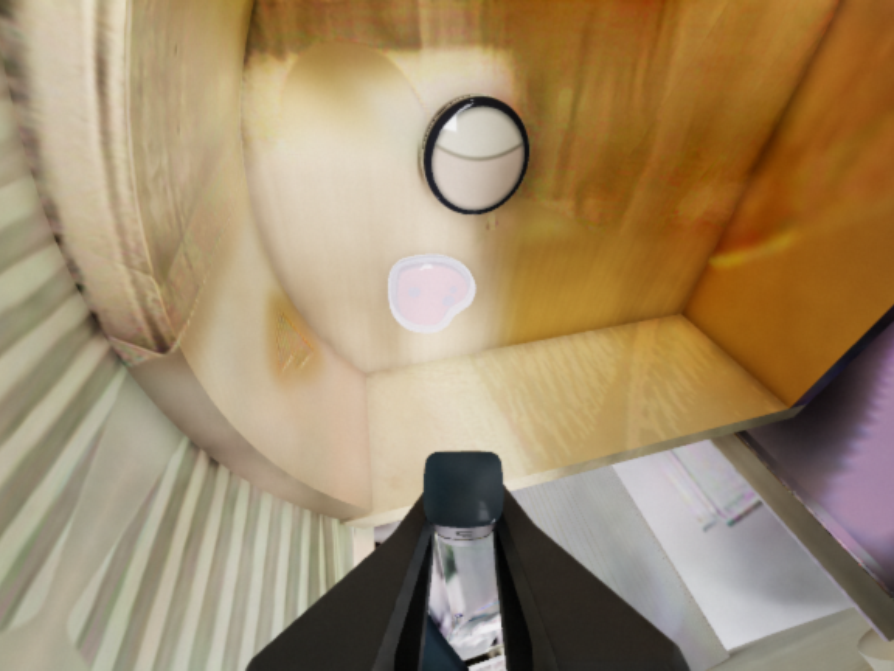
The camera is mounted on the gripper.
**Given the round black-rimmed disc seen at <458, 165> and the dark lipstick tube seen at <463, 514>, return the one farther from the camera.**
It would be the round black-rimmed disc.

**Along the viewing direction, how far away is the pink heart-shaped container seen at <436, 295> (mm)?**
The camera is 213 mm from the pink heart-shaped container seen at <436, 295>.

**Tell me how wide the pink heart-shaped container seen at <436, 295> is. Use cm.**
Looks like 5.3 cm.

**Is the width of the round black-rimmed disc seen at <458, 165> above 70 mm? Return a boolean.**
False

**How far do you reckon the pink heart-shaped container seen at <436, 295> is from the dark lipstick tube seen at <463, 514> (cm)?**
My estimate is 14.3 cm.

